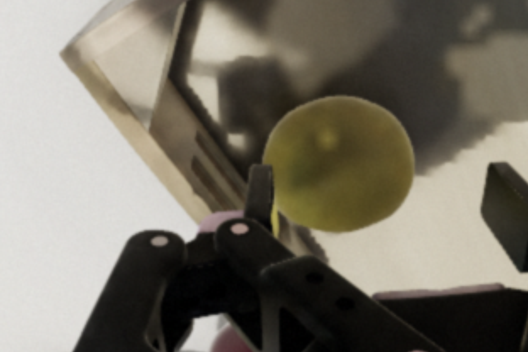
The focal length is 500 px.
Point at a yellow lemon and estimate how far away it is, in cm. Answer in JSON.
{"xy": [361, 173], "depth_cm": 17.1}
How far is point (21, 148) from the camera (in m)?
0.22
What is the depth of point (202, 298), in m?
0.11
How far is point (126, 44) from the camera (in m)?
0.15
